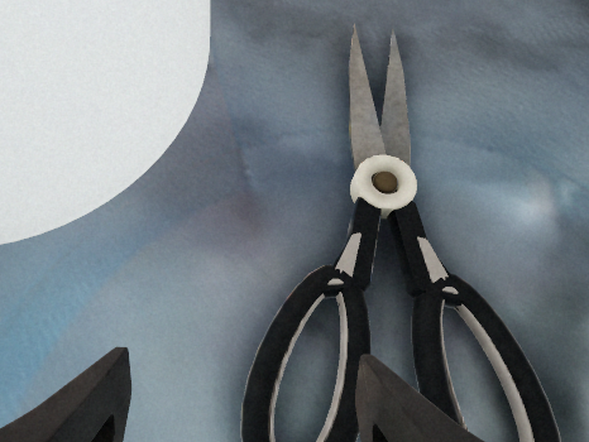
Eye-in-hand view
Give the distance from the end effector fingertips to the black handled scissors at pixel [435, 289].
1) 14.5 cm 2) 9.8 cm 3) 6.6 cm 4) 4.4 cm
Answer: 2) 9.8 cm
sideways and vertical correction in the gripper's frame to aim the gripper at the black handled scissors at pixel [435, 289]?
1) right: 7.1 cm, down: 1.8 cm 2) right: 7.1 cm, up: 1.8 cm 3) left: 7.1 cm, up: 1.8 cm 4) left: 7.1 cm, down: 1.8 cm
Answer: 1) right: 7.1 cm, down: 1.8 cm
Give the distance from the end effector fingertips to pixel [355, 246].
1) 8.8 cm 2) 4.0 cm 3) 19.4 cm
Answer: 1) 8.8 cm
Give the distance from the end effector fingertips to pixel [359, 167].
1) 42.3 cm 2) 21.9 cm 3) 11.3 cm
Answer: 3) 11.3 cm
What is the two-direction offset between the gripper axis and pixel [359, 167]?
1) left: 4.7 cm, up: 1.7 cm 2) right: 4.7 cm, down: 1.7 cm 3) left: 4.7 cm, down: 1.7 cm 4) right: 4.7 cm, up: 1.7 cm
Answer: 4) right: 4.7 cm, up: 1.7 cm
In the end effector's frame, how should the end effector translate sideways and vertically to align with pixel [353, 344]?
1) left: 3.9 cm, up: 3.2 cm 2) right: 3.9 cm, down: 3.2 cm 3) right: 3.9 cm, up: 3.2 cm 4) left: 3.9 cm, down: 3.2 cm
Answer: 2) right: 3.9 cm, down: 3.2 cm
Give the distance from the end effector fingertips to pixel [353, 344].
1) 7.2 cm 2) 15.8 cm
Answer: 1) 7.2 cm
